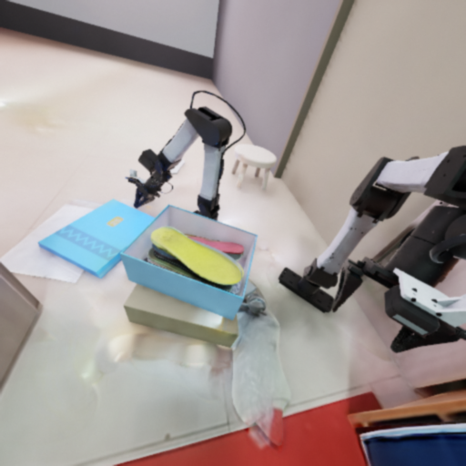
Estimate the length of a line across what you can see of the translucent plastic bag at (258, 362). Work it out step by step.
True size ~ 12.0 cm
Edges: (233, 362), (280, 362)
Size in pixels = 280 - 233 = 47 px
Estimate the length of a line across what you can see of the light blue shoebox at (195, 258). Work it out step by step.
True size ~ 30.0 cm
Edges: (137, 236), (248, 279)
Size in pixels = sqrt((248 - 137)**2 + (279 - 236)**2) = 119 px
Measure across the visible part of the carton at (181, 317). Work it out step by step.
True size ~ 28.5 cm
Edges: (125, 300), (239, 335)
Size in pixels = sqrt((239 - 125)**2 + (335 - 300)**2) = 119 px
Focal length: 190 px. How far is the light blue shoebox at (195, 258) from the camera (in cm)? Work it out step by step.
Depth = focal length * true size / size in pixels = 190 * 30.0 / 119 = 47.9 cm
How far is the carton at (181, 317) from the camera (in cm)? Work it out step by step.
Depth = focal length * true size / size in pixels = 190 * 28.5 / 119 = 45.5 cm
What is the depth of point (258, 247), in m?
0.832
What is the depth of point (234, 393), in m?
0.437
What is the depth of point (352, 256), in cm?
79.9
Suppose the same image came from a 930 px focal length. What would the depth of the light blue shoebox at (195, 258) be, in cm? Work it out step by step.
Depth = focal length * true size / size in pixels = 930 * 30.0 / 119 = 234.5 cm
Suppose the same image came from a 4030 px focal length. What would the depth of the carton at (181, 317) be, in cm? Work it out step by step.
Depth = focal length * true size / size in pixels = 4030 * 28.5 / 119 = 965.2 cm
